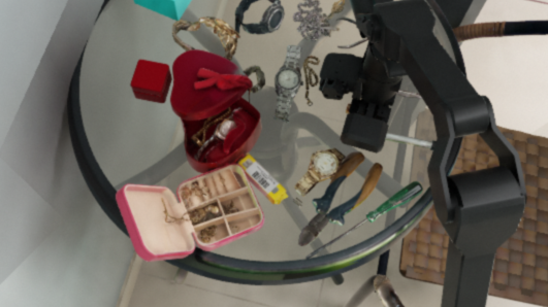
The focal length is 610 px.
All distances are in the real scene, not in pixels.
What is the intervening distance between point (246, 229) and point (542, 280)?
0.73 meters

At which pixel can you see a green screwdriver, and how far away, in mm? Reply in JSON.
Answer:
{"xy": [403, 199], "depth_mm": 943}

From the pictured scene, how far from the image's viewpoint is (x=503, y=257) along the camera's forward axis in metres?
1.30

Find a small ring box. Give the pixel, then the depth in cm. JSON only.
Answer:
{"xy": [156, 75], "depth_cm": 98.4}

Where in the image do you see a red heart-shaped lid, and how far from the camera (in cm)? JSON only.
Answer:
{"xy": [210, 83], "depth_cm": 95.8}

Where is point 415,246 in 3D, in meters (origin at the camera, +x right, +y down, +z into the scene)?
(0.299, 0.198, 1.296)

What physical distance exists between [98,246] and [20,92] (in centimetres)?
55.4

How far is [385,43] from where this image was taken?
2.382 feet

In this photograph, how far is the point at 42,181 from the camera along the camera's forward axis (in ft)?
3.31

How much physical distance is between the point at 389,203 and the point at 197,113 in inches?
12.83

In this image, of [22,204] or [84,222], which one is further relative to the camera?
[84,222]

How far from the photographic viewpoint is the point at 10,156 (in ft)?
2.91

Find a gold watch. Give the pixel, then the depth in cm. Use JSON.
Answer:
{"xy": [320, 164], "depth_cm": 96.3}

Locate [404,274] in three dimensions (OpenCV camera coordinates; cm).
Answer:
(27.2, 25.4, 128.0)

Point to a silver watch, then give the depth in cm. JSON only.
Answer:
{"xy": [283, 86], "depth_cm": 101.1}

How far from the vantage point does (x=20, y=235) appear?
3.184 feet

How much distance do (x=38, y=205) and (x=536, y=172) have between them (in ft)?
3.43

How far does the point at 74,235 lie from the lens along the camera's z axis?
1.20 metres

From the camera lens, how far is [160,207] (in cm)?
89.9

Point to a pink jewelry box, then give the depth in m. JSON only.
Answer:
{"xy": [150, 214], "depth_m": 0.871}

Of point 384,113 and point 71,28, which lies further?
point 71,28

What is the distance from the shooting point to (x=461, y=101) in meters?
0.60

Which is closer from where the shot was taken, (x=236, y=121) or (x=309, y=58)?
(x=236, y=121)
